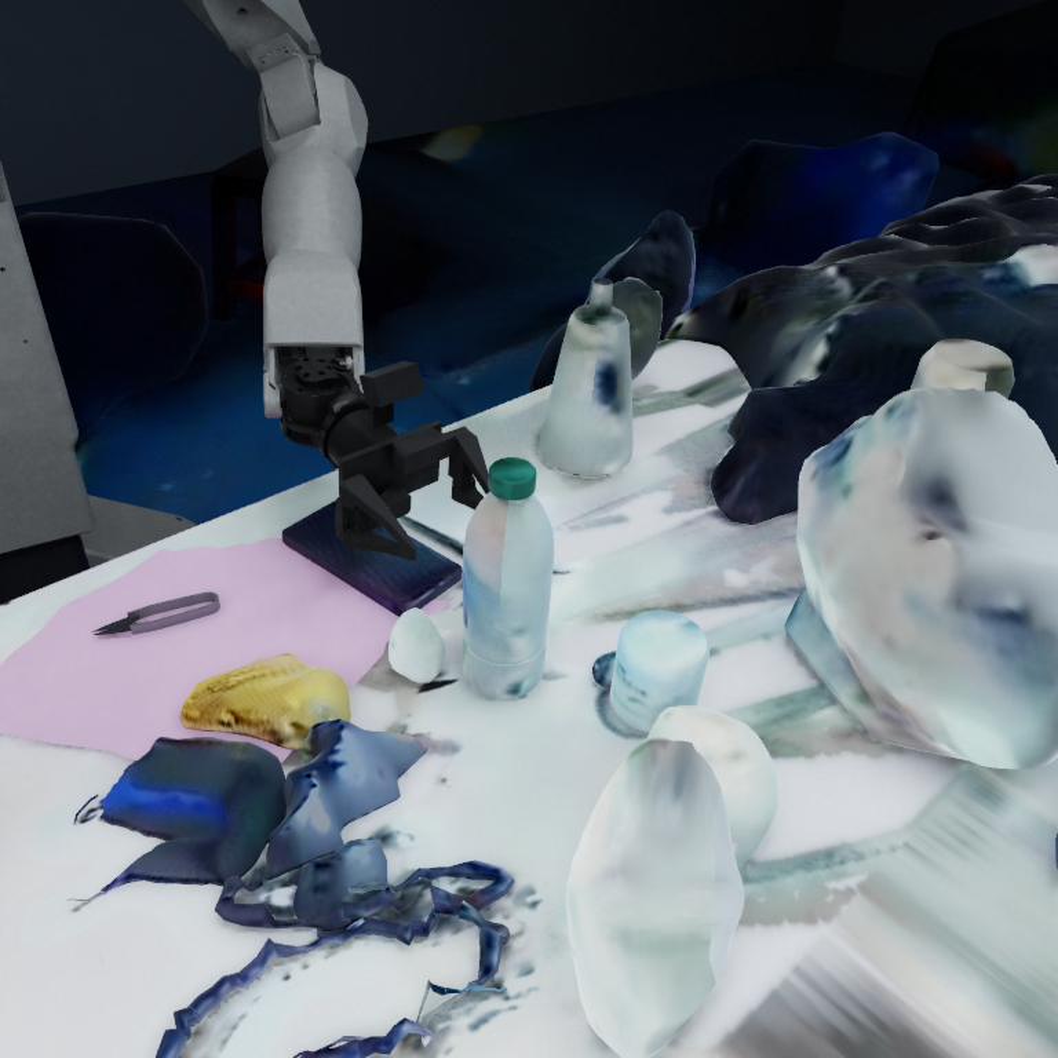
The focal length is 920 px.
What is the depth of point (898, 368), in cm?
101.8
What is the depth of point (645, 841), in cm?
52.2
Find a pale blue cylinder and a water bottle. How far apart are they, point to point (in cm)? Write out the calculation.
Pale blue cylinder: at (661, 641), depth ≈ 70.3 cm
Water bottle: at (520, 587), depth ≈ 67.1 cm
Offset in the image plane ≈ 11.7 cm
Depth offset = 70.3 - 67.1 = 3.2 cm
Distance = √(offset in the image plane² + depth offset²) = √(11.7² + 3.2²) = 12.1 cm
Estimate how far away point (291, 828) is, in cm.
60.6
